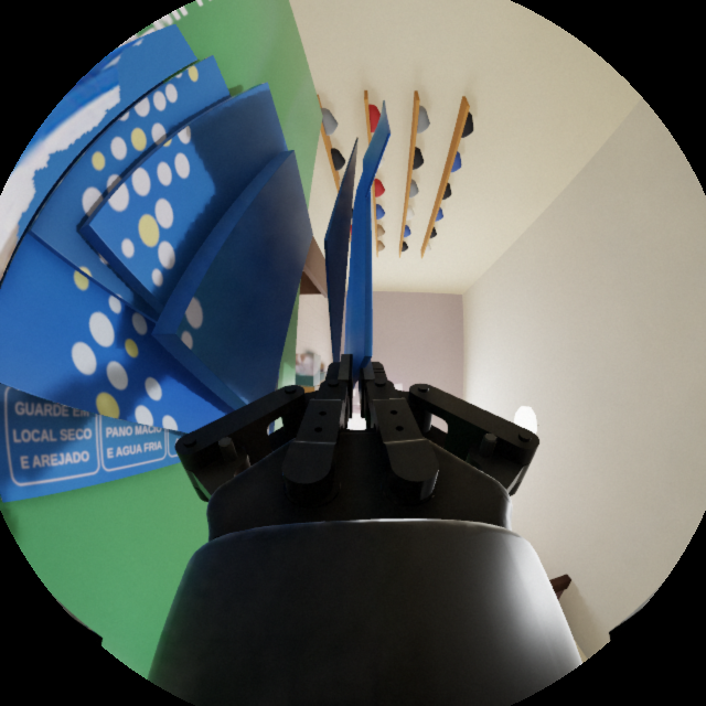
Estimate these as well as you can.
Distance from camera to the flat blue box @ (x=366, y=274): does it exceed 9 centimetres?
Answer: Yep.
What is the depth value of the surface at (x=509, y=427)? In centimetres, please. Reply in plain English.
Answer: 8.1 centimetres or so.
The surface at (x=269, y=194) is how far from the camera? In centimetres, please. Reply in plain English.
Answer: Approximately 22.3 centimetres.
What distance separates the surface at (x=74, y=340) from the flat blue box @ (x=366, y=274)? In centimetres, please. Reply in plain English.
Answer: 16.5 centimetres or so.
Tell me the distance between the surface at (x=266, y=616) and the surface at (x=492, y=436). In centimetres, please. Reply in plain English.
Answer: Approximately 8.3 centimetres.
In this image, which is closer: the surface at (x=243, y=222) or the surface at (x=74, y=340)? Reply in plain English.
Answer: Closer: the surface at (x=74, y=340)
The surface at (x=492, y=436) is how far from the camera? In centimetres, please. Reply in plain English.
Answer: The camera is 7.8 centimetres from the surface at (x=492, y=436).
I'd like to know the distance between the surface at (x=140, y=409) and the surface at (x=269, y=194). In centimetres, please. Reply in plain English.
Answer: Around 22.0 centimetres, point to point.
